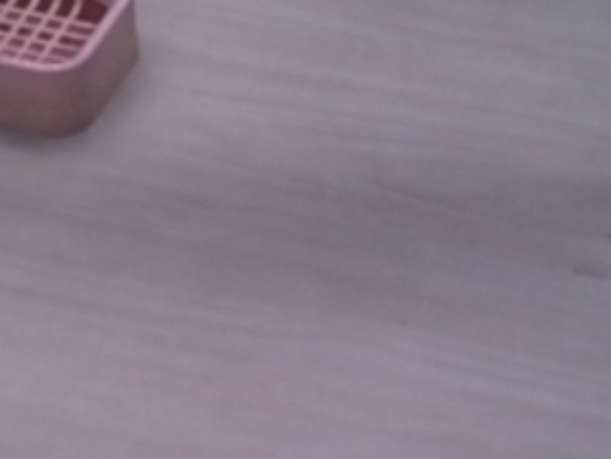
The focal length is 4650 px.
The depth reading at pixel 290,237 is 1.9 m.
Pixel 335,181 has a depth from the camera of 1.9 m.
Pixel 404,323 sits 1.8 m from the camera.
